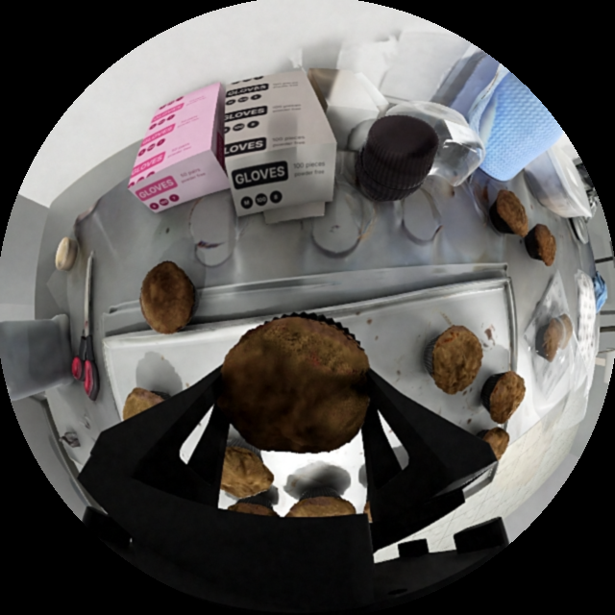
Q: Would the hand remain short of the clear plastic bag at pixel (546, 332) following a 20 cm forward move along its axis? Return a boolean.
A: false
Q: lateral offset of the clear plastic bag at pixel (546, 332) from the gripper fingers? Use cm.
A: Roughly 41.3 cm to the right.
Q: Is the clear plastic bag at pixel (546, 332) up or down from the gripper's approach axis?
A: Move the gripper down.
